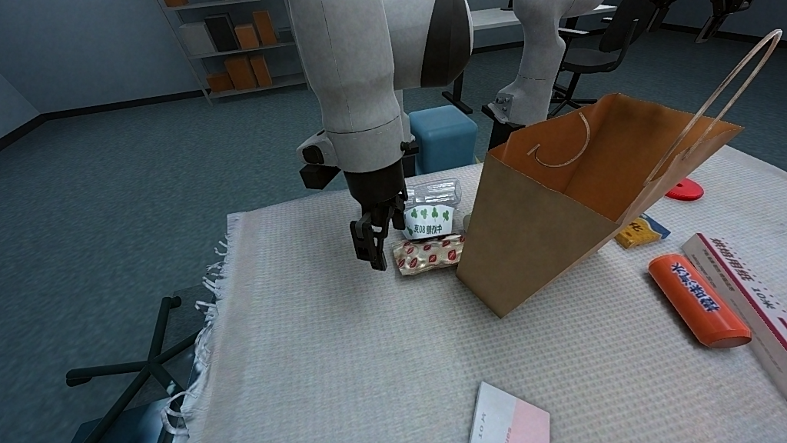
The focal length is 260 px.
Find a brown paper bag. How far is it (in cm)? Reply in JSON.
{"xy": [605, 179], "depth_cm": 45.9}
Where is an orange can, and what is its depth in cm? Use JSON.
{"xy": [703, 300], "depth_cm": 39.2}
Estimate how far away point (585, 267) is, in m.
0.503
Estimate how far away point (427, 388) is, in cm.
37.5
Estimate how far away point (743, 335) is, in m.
0.355
